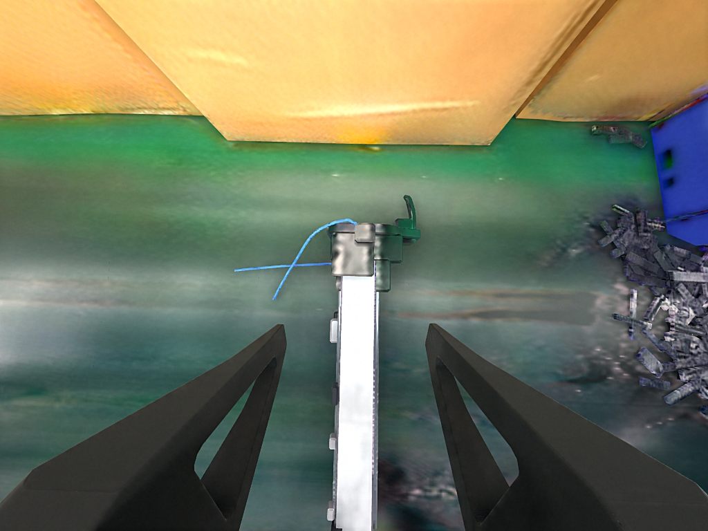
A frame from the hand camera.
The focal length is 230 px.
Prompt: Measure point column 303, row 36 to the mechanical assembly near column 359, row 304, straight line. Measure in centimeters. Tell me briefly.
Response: Just about 18.4 centimeters.

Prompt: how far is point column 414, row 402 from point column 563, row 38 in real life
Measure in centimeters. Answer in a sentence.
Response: It comes to 29.3 centimeters.

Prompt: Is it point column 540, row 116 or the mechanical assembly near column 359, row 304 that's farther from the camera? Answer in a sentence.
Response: Point column 540, row 116 lies farther out.

